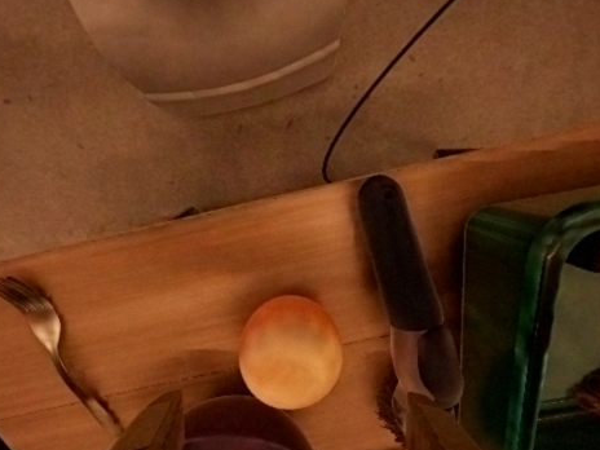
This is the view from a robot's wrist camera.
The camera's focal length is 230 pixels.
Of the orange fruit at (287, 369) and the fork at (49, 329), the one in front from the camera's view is the orange fruit.
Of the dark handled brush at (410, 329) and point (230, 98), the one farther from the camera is point (230, 98).
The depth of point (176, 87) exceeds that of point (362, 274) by 0.202 m.
